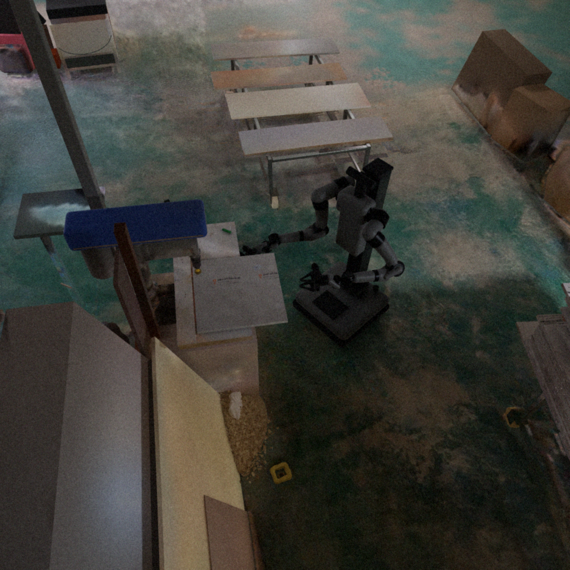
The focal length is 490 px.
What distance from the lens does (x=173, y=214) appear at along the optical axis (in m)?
2.175

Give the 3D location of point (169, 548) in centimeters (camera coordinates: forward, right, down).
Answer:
(181.9, -42.5, 97.1)

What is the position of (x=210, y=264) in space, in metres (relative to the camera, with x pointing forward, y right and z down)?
(2.620, -0.394, -0.111)

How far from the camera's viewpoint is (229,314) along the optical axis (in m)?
2.424

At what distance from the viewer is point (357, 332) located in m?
3.276

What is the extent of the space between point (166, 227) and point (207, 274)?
480 mm

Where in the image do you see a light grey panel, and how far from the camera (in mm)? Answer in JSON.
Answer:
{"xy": [252, 292], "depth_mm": 2512}

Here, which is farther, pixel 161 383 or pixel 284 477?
pixel 284 477

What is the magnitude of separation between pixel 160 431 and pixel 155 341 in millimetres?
439

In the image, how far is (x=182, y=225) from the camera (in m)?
2.162

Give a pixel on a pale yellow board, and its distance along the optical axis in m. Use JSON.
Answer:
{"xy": [188, 501], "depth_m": 2.084}

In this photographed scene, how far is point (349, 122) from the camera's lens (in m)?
4.010

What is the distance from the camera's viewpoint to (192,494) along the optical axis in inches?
84.38

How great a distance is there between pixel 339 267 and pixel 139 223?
1703 mm

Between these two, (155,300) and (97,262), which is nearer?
(97,262)

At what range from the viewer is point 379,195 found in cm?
267.2

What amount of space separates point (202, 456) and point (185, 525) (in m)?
0.422

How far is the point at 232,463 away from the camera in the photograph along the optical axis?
9.009 ft

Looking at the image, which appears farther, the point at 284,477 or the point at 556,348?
the point at 284,477
